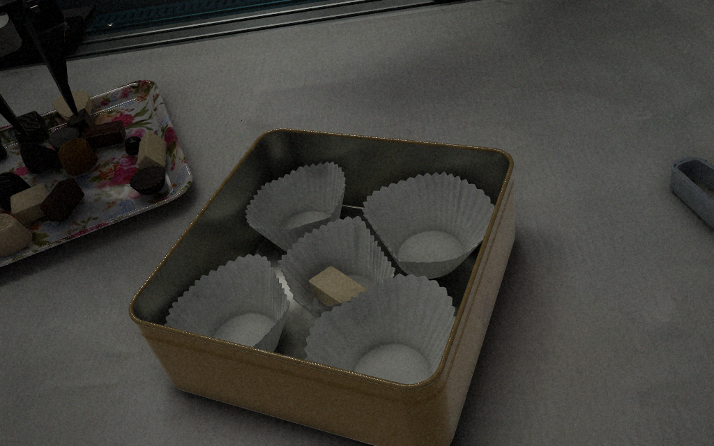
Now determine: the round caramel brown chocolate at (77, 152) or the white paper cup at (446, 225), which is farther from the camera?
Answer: round caramel brown chocolate
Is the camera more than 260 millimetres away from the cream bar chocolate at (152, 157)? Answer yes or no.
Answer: yes
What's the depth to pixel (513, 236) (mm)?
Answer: 421
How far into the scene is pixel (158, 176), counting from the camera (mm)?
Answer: 519
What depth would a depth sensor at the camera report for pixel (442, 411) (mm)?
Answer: 308
